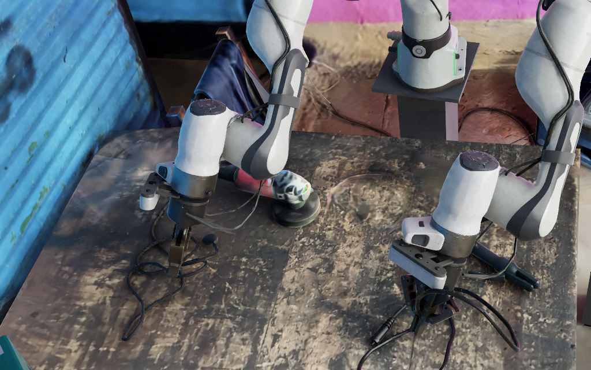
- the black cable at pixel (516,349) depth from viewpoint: 1.42 m.
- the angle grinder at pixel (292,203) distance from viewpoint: 1.82 m.
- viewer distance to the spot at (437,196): 1.84 m.
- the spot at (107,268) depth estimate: 1.84 m.
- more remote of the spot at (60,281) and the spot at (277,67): The spot at (60,281).
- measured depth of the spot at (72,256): 1.88 m.
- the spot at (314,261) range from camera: 1.76 m.
